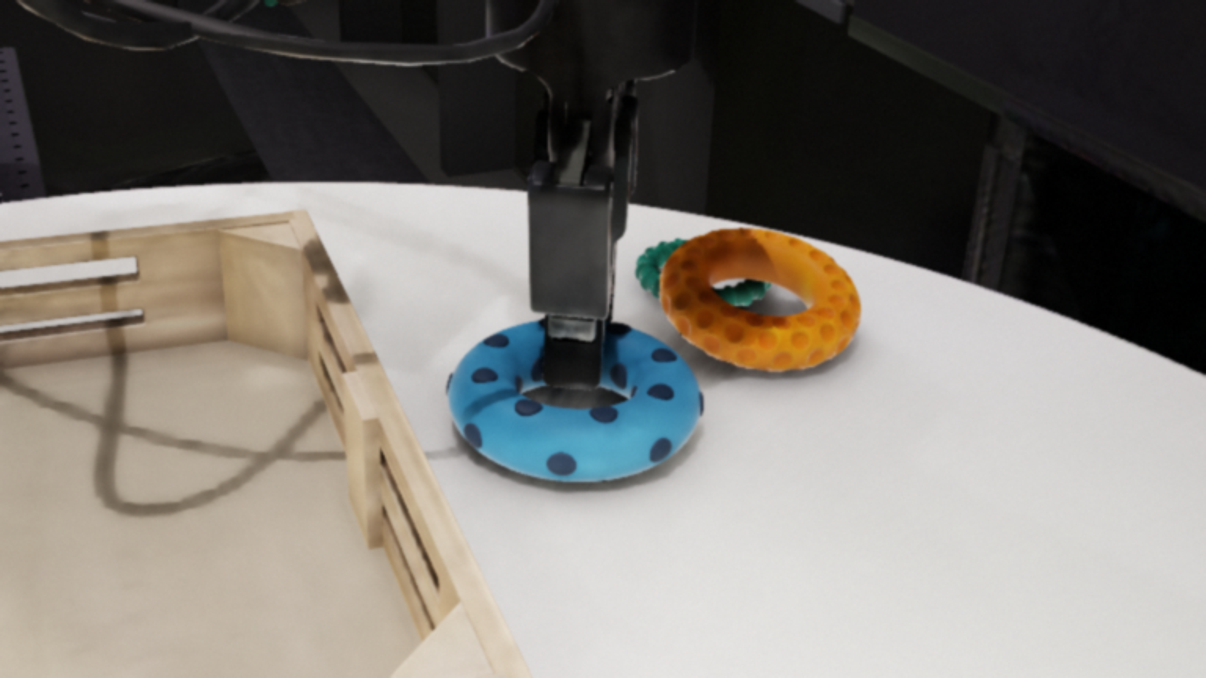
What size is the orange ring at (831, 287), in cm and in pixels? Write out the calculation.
Physical size ~ 8.7 cm
Edge pixels: (662, 267), (855, 331)
Size in pixels = sqrt((855 - 662)**2 + (331 - 267)**2) = 203 px
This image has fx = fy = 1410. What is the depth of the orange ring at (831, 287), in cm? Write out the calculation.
Distance = focal length * physical size / size in pixels = 1410 * 8.7 / 203 = 60.4 cm
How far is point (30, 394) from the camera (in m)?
0.548
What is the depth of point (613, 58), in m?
0.478
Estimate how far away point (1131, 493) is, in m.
0.530
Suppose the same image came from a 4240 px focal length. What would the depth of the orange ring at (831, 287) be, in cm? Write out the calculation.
Distance = focal length * physical size / size in pixels = 4240 * 8.7 / 203 = 181.7 cm
